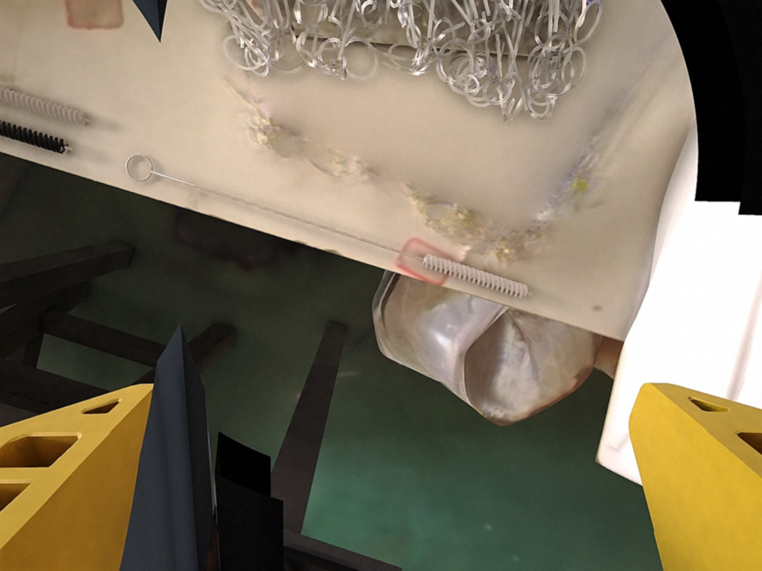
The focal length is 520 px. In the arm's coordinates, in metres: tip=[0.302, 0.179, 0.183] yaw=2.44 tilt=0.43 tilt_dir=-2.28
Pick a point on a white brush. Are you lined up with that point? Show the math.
White brush: pixel (481, 276)
Where the gripper would land: (386, 248)
Error right in the picture ≈ 0.066 m
Error up in the picture ≈ -0.020 m
Picture right, in the arm's axes = (cos(yaw), sin(yaw)) = (cos(2.44), sin(2.44)) = (-0.764, 0.645)
Picture up, in the arm's axes = (-sin(yaw), cos(yaw)) = (-0.645, -0.764)
Move = error right × picture right + error up × picture up = 0.066 × (-0.764, 0.645) + (-0.020) × (-0.645, -0.764) = (-0.038, 0.058) m
Target = tip + move = (0.302, 0.179) + (-0.038, 0.058) = (0.264, 0.237) m
Distance to move = √((-0.038)² + 0.058²) = 0.069 m
Lined up (within 0.02 m)? 0.069 ≥ 0.02, so no
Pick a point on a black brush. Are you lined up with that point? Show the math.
Black brush: pixel (47, 139)
Where the gripper would land: (386, 248)
Error right in the picture ≈ -0.224 m
Error up in the picture ≈ 0.073 m
Picture right, in the arm's axes = (cos(yaw), sin(yaw)) = (cos(2.44), sin(2.44)) = (-0.764, 0.645)
Picture up, in the arm's axes = (-sin(yaw), cos(yaw)) = (-0.645, -0.764)
Move = error right × picture right + error up × picture up = -0.224 × (-0.764, 0.645) + 0.073 × (-0.645, -0.764) = (0.124, -0.200) m
Target = tip + move = (0.302, 0.179) + (0.124, -0.200) = (0.426, -0.021) m
Distance to move = √(0.124² + (-0.200)²) = 0.235 m
Lined up (within 0.02 m)? 0.235 ≥ 0.02, so no
